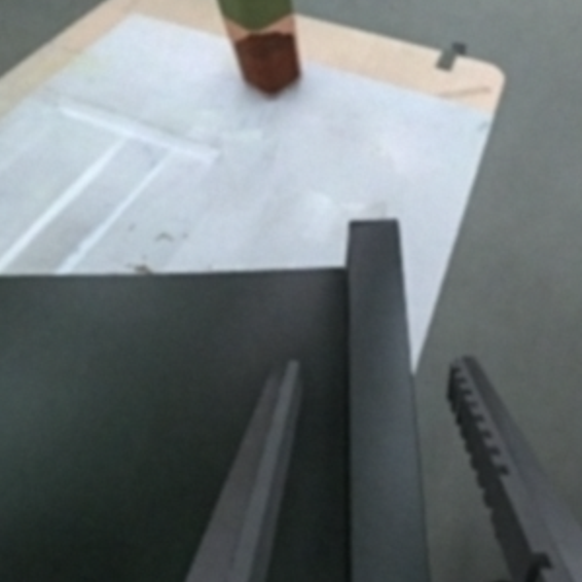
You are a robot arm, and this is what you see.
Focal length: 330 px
The camera sees the surface at (71, 398) at a depth of 12.2 cm.
From the viewpoint of this photo, the surface at (242, 28) is 30.3 cm away.
Measured from the camera, the surface at (407, 394) is 7.2 cm away.
The depth of the surface at (403, 215) is 28.8 cm.
The surface at (37, 162) sits 38.3 cm from the camera.
The depth of the surface at (376, 152) is 31.8 cm.
The distance between the camera and the surface at (473, 65) comes out to 36.6 cm.
